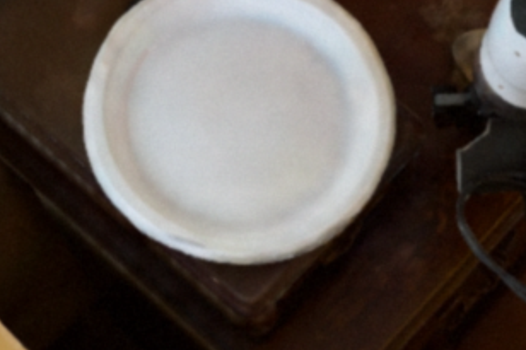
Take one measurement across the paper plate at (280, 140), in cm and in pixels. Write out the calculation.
Actual size ≈ 26.2 cm
Edges: (83, 119), (396, 119)
Size in the image = 396 - 83 = 313 px
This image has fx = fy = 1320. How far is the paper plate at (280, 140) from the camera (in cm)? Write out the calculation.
Distance = focal length * actual size / size in the image = 1320 * 26.2 / 313 = 110.5 cm
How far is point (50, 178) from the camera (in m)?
1.269
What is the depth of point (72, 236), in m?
1.591
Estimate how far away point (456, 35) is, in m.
1.341
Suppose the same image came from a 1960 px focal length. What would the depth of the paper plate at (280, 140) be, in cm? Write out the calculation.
Distance = focal length * actual size / size in the image = 1960 * 26.2 / 313 = 164.1 cm
